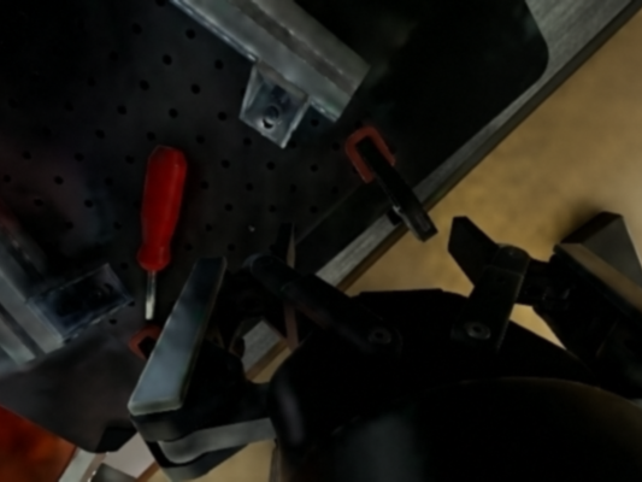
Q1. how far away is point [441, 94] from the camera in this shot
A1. 24.7 cm.

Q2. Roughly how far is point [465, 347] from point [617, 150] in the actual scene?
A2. 36.3 cm.

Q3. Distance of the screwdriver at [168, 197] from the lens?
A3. 22.6 cm.

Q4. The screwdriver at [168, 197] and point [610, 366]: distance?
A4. 25.3 cm.

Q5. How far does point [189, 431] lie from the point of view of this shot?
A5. 6.9 cm.

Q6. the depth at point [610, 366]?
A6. 7.3 cm.

